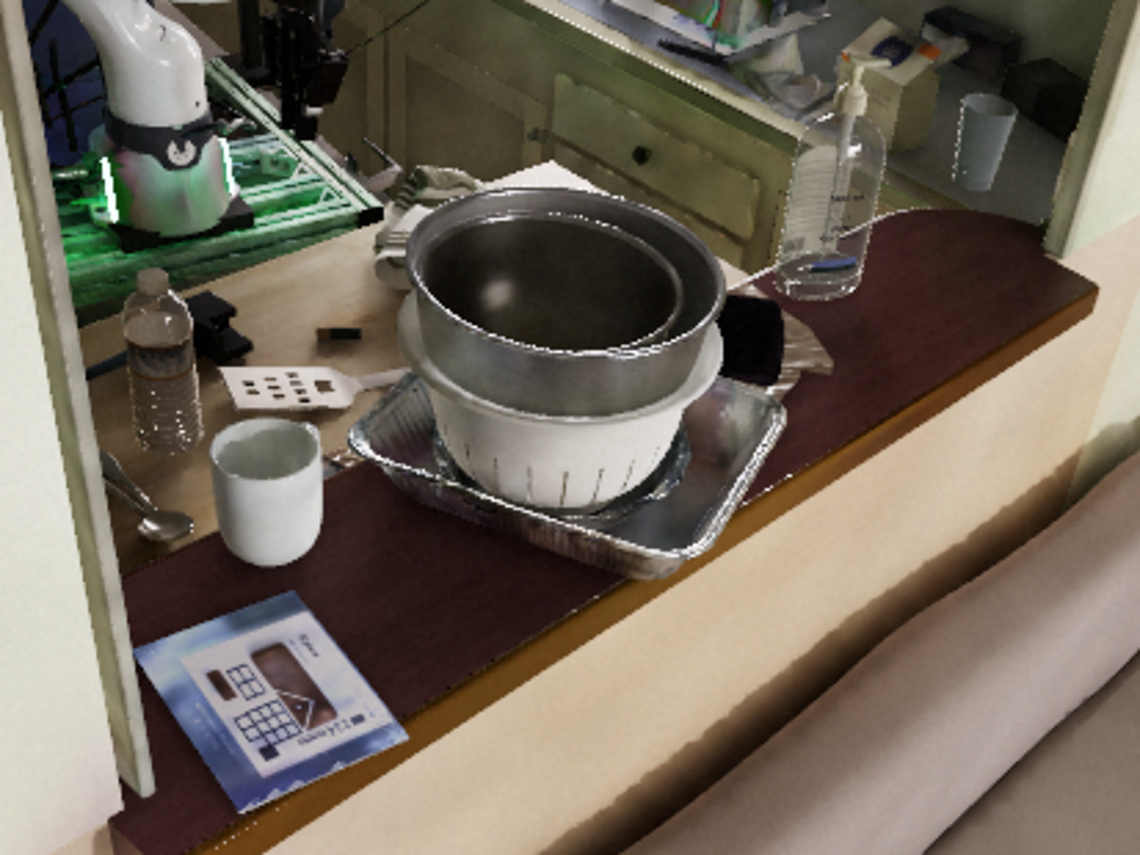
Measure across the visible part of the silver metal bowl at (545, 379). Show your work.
Physical span ≈ 24.0 cm
Edge pixels: (417, 302), (725, 302)
Apparent span = 725 - 417 = 308 px
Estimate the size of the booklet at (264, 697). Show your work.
Physical span ≈ 13.3 cm
Edge pixels: (193, 746), (339, 647)
Apparent span = √((339 - 193)² + (746 - 647)²) = 176 px
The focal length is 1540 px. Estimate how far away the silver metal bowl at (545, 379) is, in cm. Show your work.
Depth = focal length · physical span / apparent span = 1540 · 24.0 / 308 = 120.0 cm
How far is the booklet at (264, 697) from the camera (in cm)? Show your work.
Depth = focal length · physical span / apparent span = 1540 · 13.3 / 176 = 116.4 cm
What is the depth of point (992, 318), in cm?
171.5
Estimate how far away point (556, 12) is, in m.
2.607
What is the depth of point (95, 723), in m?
0.977
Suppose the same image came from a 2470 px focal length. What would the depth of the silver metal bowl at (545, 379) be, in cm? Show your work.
Depth = focal length · physical span / apparent span = 2470 · 24.0 / 308 = 192.5 cm
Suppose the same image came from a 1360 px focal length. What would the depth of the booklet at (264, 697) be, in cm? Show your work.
Depth = focal length · physical span / apparent span = 1360 · 13.3 / 176 = 102.8 cm
